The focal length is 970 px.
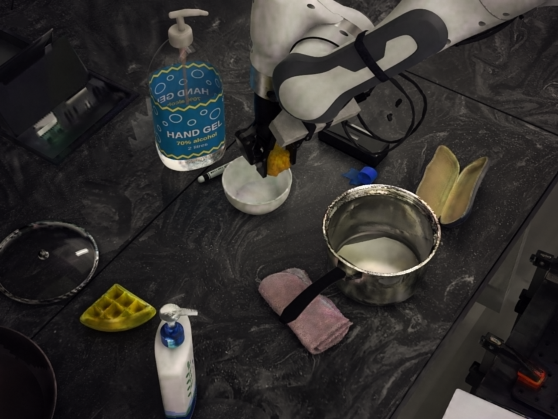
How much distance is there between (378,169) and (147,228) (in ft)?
1.346

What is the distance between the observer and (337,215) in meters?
1.510

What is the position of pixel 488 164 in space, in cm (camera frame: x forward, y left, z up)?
(161.9, -34.9, 7.5)

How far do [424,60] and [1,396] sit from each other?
1.004m

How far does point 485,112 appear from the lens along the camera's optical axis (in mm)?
1777

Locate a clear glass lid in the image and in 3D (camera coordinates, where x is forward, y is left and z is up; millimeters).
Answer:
(47, 262), at (1505, 359, -82)

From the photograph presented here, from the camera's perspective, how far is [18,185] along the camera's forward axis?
5.414 ft

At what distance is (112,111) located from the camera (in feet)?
5.808

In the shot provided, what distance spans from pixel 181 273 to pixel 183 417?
0.889 ft

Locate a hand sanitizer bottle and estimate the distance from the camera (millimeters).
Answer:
[182,119], 1572 millimeters

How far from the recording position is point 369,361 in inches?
55.92

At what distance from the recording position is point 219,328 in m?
1.457

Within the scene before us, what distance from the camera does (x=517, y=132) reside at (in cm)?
174.2

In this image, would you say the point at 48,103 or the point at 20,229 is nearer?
the point at 20,229

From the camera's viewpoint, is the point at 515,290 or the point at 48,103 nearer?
the point at 48,103

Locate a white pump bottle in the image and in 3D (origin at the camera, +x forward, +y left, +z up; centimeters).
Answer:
[176,405], at (130.2, 13.7, -26.2)

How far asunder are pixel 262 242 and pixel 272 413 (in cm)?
31.3

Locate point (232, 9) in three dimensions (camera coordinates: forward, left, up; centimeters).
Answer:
(197.8, 9.5, 40.6)

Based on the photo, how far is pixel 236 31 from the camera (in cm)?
193.1

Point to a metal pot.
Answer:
[388, 264]

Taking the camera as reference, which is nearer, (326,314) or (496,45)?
(326,314)
